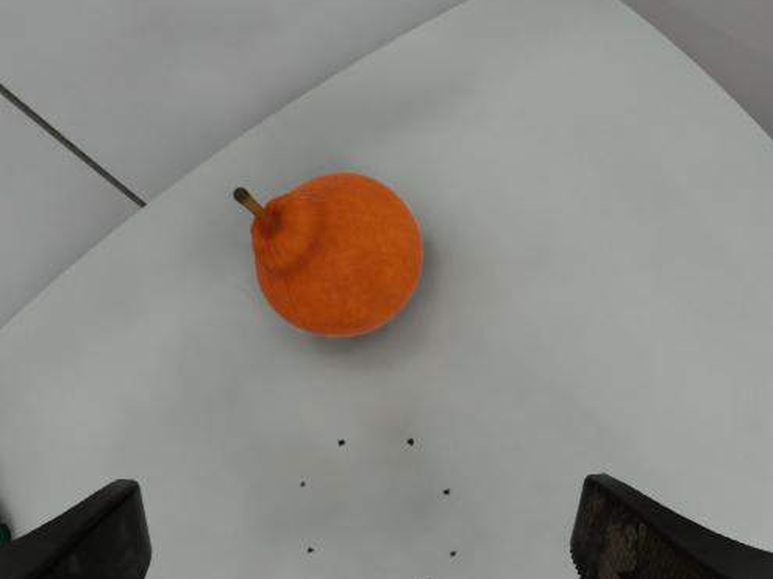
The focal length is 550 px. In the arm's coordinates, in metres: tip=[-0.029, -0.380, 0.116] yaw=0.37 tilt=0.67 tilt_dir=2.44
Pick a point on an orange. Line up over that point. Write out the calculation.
Orange: at (319, 244)
Where the gripper would land: (459, 503)
Gap right in the image: about -0.043 m
Gap up in the image: about 0.107 m
Image right, in the arm's axes = (cos(yaw), sin(yaw)) = (cos(0.37), sin(0.37)) = (0.932, 0.362)
Image up, in the arm's axes = (-sin(yaw), cos(yaw)) = (-0.362, 0.932)
Move = gap right * image right + gap up * image up = -0.043 * (0.932, 0.362) + 0.107 * (-0.362, 0.932) = (-0.079, 0.084) m
Target = tip + move = (-0.029, -0.380) + (-0.079, 0.084) = (-0.108, -0.296) m
Distance to move = sqrt((-0.079)^2 + 0.084^2) = 0.115 m
Lined up before moving (within 0.02 m)? 0.115 >= 0.02, so no
